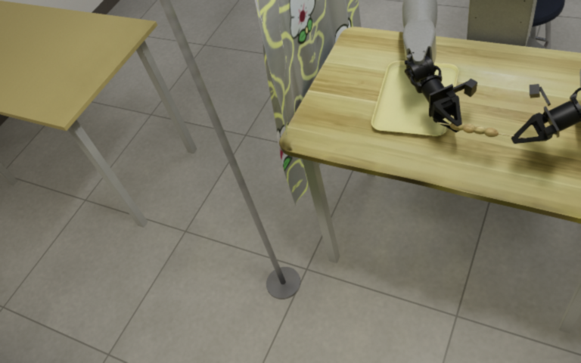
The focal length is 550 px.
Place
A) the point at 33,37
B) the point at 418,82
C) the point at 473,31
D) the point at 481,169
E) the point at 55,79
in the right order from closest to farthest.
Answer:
the point at 481,169 < the point at 418,82 < the point at 473,31 < the point at 55,79 < the point at 33,37

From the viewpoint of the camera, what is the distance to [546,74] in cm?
161.9

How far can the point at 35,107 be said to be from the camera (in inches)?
78.33

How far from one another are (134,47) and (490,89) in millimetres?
1318

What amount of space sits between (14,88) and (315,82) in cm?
117.7

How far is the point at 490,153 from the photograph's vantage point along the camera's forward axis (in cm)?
147.9

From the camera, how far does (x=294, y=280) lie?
7.145 ft

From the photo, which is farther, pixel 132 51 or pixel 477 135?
pixel 132 51

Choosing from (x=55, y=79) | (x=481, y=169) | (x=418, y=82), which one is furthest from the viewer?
(x=55, y=79)

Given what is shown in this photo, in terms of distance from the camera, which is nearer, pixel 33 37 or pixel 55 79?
pixel 55 79

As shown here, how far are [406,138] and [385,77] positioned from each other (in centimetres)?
25.5

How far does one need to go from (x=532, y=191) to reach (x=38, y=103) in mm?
1682

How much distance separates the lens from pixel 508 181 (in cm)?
141.5

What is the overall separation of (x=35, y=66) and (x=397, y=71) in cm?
141.4

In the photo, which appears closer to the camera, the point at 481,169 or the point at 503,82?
the point at 481,169

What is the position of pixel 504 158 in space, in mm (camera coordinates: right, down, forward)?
(574, -62, 1461)

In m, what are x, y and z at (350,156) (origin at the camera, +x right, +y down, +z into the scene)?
(0.173, -0.073, 1.567)

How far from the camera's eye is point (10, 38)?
232.1 cm

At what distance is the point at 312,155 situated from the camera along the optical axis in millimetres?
1596

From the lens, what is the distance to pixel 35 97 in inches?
79.79

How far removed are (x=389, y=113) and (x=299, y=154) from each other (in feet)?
0.978

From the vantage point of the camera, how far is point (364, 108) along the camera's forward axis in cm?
167.3

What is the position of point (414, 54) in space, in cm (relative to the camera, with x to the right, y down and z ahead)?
(34.3, -35.3, 151.3)
